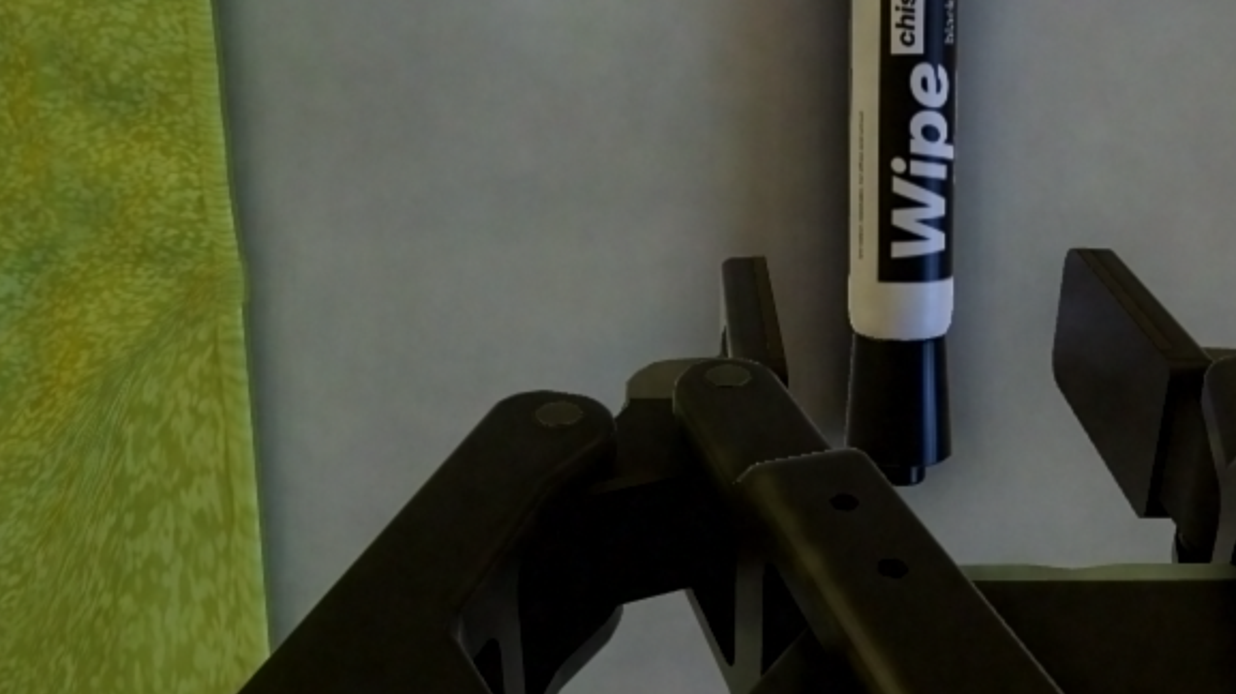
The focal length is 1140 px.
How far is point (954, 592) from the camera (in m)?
0.085
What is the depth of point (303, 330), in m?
0.219
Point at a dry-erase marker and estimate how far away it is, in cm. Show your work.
Position in the image: (900, 24)
Edge pixels: (850, 61), (957, 62)
Size in the image = √((957 - 850)² + (62 - 61)²) = 107 px
True size ≈ 1.8 cm
Distance = focal length × true size / size in the image = 1140 × 1.8 / 107 = 19.2 cm
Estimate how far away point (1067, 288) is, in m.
0.165
